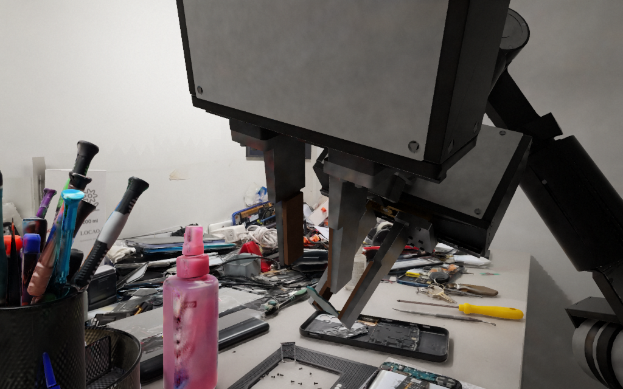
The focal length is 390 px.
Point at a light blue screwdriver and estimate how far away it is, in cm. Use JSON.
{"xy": [64, 253], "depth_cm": 27.7}
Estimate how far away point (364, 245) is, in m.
0.821
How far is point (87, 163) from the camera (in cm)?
33.2
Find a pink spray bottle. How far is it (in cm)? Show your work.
Pixel: (201, 329)
Edge pixels: (163, 321), (218, 321)
Size in the image = 218 - 163 = 55 px
Actual size ≈ 4.7 cm
Depth = focal length × actual size / size in the image = 390 × 4.7 / 55 = 33.3 cm
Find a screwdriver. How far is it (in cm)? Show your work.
Pixel: (94, 260)
Edge pixels: (75, 286), (141, 179)
Size in the image = √((141 - 75)² + (286 - 179)²) = 126 px
Actual size ≈ 9.6 cm
Depth = focal length × actual size / size in the image = 390 × 9.6 / 126 = 29.7 cm
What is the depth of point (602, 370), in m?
0.376
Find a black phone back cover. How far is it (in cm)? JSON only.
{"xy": [435, 344], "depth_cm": 44.7}
